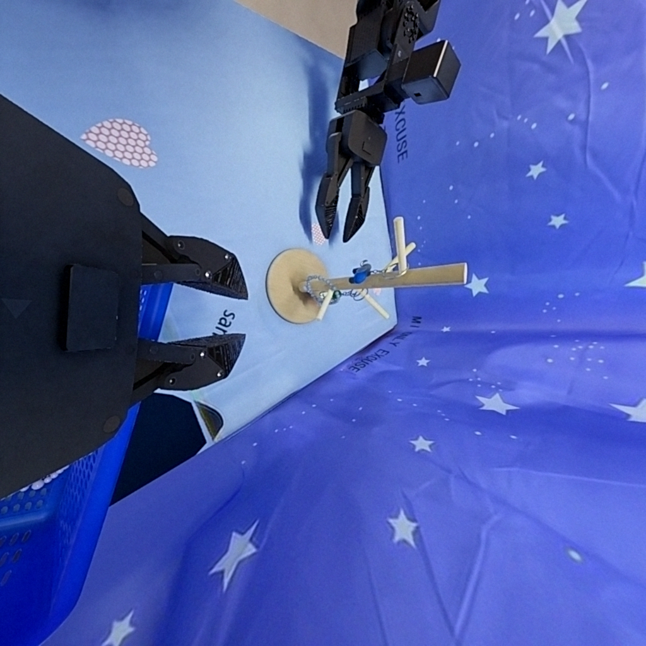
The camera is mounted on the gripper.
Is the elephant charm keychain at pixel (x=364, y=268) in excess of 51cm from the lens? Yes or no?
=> no
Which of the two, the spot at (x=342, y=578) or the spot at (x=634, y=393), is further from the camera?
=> The spot at (x=634, y=393), by depth.
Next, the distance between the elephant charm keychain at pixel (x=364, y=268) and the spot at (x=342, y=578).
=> approx 27.2cm
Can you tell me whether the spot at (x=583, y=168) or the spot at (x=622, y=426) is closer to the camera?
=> The spot at (x=622, y=426) is closer to the camera.
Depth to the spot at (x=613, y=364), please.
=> The spot at (x=613, y=364) sits about 28.2cm away.
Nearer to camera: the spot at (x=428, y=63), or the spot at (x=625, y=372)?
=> The spot at (x=428, y=63) is nearer the lens.
